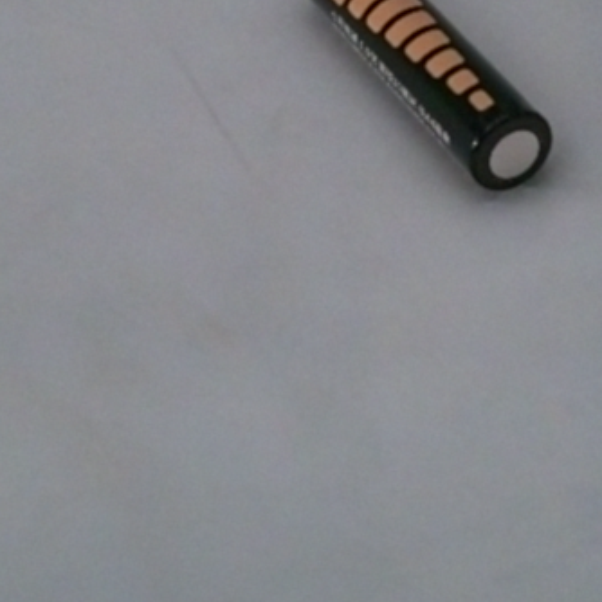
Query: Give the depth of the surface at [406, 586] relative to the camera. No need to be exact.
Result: 0.20 metres, roughly.
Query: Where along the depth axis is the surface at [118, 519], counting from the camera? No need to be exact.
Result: Its depth is about 0.21 metres.
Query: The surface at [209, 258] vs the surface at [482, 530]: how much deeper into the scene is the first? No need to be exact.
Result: 0.03 metres behind.
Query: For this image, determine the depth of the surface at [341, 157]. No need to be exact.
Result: Depth: 0.25 metres.
